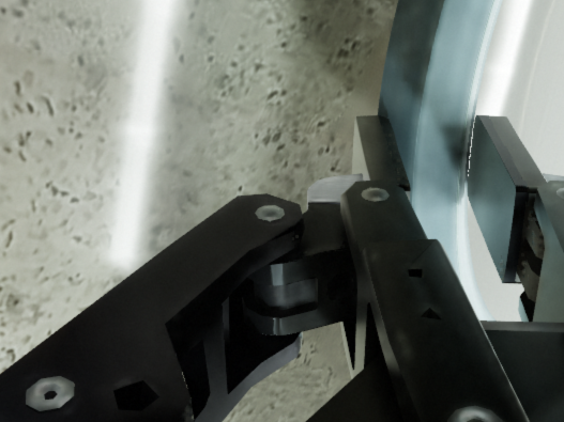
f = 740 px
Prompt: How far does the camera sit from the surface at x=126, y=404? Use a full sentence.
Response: The range from the camera to the surface at x=126, y=404 is 9 cm.

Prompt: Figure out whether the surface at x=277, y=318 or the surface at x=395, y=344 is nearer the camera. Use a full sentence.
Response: Depth-wise, of the surface at x=395, y=344 and the surface at x=277, y=318, the nearer is the surface at x=395, y=344.

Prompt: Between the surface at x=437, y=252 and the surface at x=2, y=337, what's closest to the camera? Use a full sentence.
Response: Of the surface at x=2, y=337 and the surface at x=437, y=252, the one nearer the lens is the surface at x=437, y=252.

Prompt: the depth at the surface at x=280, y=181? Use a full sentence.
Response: The distance between the lens and the surface at x=280, y=181 is 29 cm.

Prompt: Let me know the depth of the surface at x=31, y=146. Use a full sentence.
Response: From the lens, the surface at x=31, y=146 is about 21 cm away.

